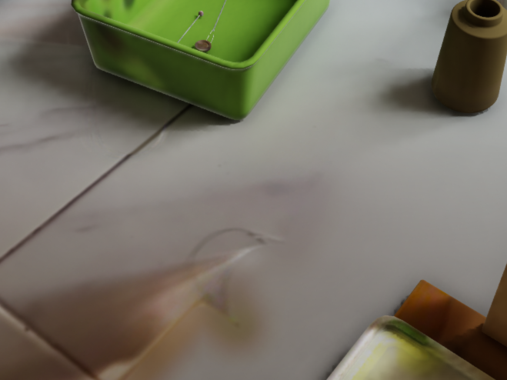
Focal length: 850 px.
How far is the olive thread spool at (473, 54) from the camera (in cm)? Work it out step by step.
Physical size ≈ 4.1 cm
Endpoints: (441, 46), (505, 62)
Apparent size = √((505 − 441)² + (62 − 46)²) = 66 px
Distance from the camera = focal length × physical size ÷ apparent size = 850 × 4.1 ÷ 66 = 52.8 cm
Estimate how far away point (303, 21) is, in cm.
55.7
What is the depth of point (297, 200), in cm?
48.8
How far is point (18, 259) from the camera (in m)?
0.445
